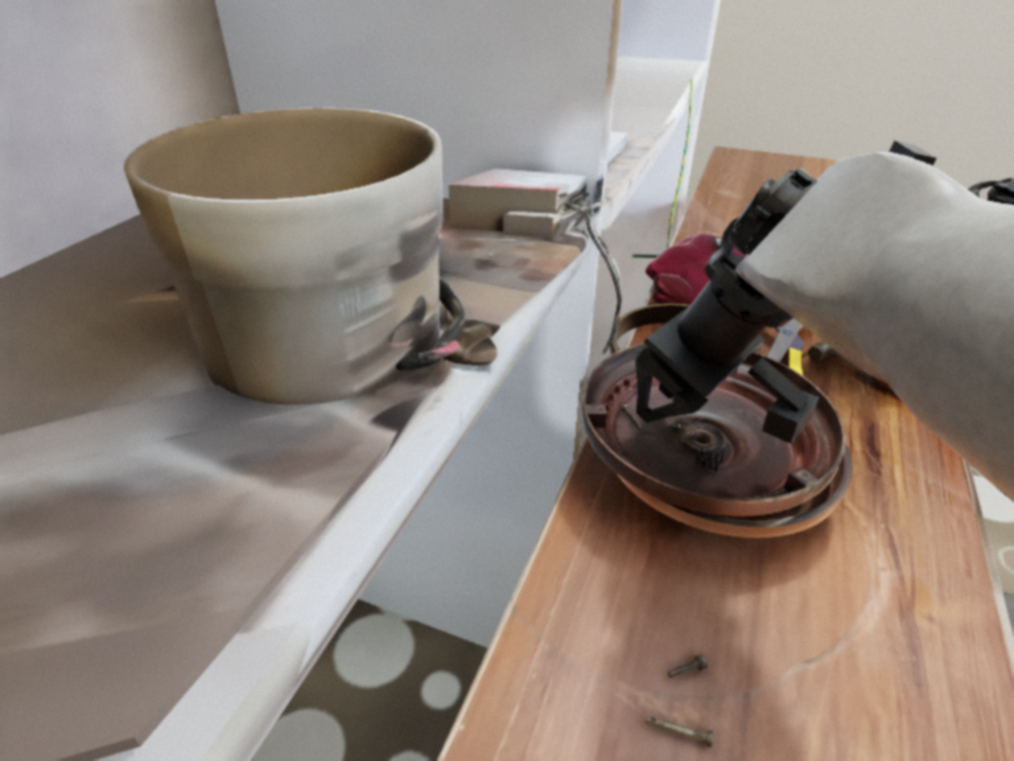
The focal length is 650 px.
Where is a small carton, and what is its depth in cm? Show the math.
Pixel: (510, 197)
Endpoints: (449, 197), (564, 206)
Apparent size = √((564 - 449)² + (206 - 197)²) = 115 px
Actual size ≈ 9.5 cm
Depth = focal length × actual size / apparent size = 650 × 9.5 / 115 = 53.7 cm
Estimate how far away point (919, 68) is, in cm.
189.0
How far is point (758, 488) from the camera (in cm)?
56.9
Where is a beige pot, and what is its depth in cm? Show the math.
Pixel: (312, 292)
Endpoints: (158, 259), (438, 252)
Apparent size = √((438 - 158)² + (259 - 252)²) = 280 px
Actual size ≈ 13.7 cm
Depth = focal length × actual size / apparent size = 650 × 13.7 / 280 = 31.8 cm
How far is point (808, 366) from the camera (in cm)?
79.6
